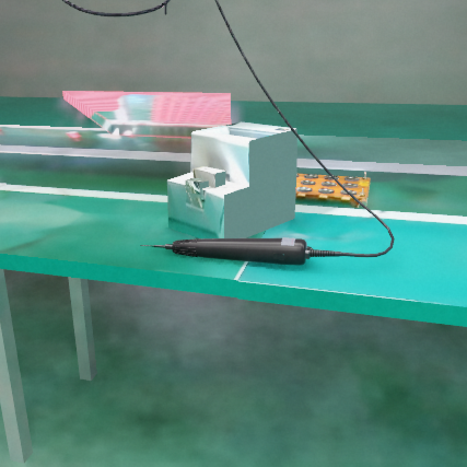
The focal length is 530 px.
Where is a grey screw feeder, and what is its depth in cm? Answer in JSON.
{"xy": [225, 196], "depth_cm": 76.2}
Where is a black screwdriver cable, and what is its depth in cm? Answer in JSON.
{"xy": [328, 253], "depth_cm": 69.2}
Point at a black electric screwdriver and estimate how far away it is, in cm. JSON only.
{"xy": [246, 246], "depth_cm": 71.6}
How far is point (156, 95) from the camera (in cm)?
240.8
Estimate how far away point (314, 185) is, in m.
1.026
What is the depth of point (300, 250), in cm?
69.3
